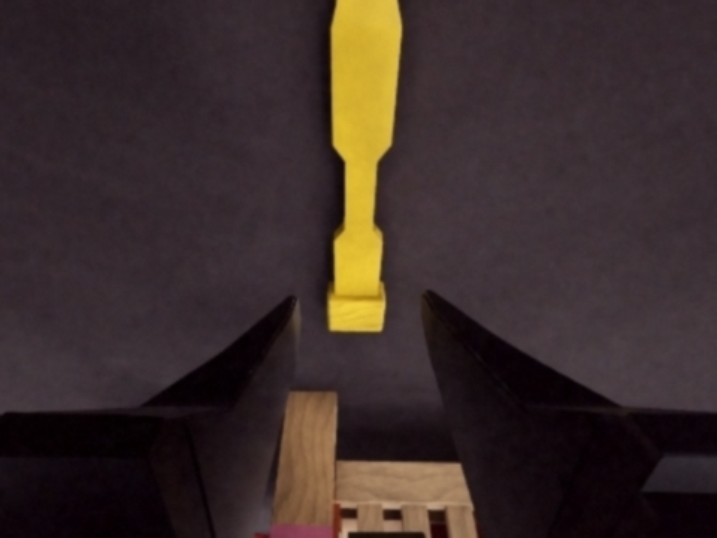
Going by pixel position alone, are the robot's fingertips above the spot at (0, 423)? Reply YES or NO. YES.
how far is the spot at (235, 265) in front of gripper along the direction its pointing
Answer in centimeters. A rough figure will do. Estimated 4 centimeters.
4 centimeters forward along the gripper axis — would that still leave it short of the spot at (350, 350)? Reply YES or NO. YES
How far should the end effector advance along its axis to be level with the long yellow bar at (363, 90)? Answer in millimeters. Close to 13 millimeters.
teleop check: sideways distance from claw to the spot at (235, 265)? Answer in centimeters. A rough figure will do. 5 centimeters left, more or less.
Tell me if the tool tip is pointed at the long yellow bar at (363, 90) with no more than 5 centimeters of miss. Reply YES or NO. NO
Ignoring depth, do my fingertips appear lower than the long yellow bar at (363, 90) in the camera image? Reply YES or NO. YES.
